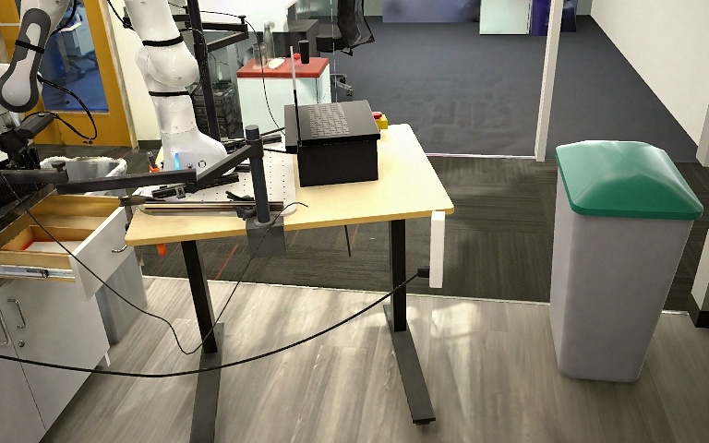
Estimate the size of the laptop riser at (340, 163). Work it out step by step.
Real size ≈ 23.8 cm
Opposite edges: (298, 167), (377, 160)
Size in pixels = √((377 − 298)² + (167 − 160)²) = 79 px
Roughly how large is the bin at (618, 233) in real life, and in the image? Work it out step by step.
Real size ≈ 89.6 cm
Opposite edges: (621, 381), (630, 141)
Size in pixels = √((630 − 621)² + (381 − 141)²) = 240 px
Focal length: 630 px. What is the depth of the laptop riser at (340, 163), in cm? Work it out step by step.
Depth = focal length × real size / size in pixels = 630 × 23.8 / 79 = 189.8 cm
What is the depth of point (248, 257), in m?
3.260
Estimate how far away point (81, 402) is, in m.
2.388
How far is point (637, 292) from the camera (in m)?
2.161
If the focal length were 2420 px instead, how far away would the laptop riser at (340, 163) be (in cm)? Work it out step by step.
Depth = focal length × real size / size in pixels = 2420 × 23.8 / 79 = 729.1 cm
